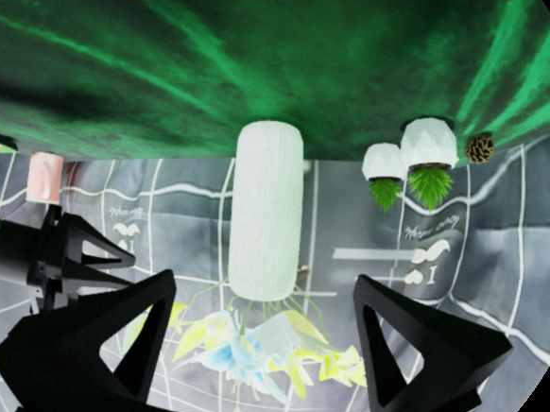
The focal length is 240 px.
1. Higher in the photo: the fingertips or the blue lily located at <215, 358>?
The fingertips are higher in the photo.
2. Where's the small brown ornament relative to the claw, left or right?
From what I can see, right.
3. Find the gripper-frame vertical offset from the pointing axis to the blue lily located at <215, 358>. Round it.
The up/down offset of the blue lily located at <215, 358> from the tool axis, in the gripper's own frame, is 6 in down.
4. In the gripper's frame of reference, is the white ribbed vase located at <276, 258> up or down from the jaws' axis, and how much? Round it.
In the gripper frame, the vertical correction needed to align with the white ribbed vase located at <276, 258> is 2 in down.
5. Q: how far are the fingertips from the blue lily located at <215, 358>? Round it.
Something like 7 in.
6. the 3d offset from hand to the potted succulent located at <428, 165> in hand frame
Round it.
6 in right, 2 in up and 4 in forward to get there.
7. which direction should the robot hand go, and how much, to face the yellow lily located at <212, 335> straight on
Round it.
Shift it 2 in left and 7 in down.
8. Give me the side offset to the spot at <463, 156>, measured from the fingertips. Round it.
12 in right, approximately.
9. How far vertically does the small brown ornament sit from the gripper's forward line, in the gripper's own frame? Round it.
Target offset 2 in up.
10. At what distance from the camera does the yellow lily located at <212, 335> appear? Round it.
Maybe 10 in.
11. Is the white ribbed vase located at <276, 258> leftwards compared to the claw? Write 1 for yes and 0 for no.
0
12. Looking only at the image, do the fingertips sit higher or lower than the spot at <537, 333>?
The fingertips are higher in the image.
